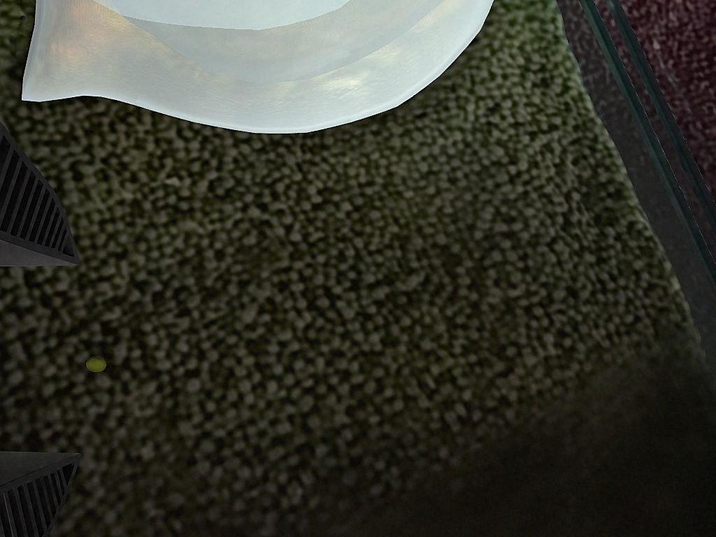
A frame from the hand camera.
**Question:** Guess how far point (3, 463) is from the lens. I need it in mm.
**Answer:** Around 159mm.

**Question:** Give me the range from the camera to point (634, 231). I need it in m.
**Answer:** It's 0.297m away.

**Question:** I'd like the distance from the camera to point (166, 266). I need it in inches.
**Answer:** Maybe 10.0in.

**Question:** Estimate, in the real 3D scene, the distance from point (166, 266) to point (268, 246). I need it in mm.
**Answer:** Straight line: 35mm.

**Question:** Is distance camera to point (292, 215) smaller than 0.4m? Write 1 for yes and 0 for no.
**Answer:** 1

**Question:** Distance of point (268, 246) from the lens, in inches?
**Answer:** Around 10.3in.

